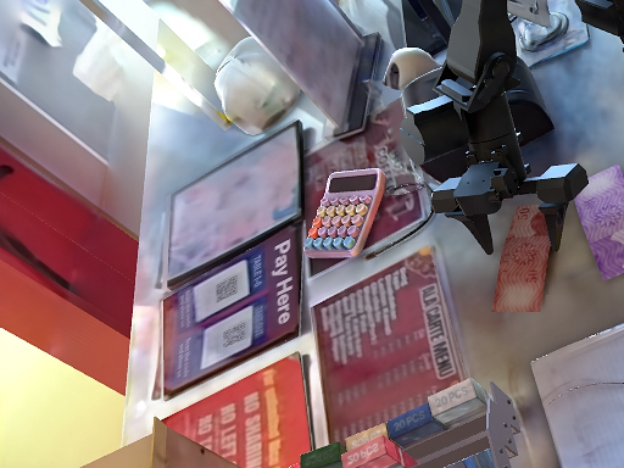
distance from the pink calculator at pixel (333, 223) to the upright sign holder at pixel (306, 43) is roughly 1.0 ft
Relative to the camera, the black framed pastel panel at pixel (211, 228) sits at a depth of 4.9 ft.
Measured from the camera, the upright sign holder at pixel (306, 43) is 4.5 ft away.
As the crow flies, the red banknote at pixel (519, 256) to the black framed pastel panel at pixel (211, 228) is 2.1 ft.
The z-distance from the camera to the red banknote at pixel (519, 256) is 3.5 ft.
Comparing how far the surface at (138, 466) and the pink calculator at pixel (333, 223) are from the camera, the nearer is the surface at (138, 466).
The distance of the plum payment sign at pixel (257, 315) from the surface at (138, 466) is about 1.4 ft.
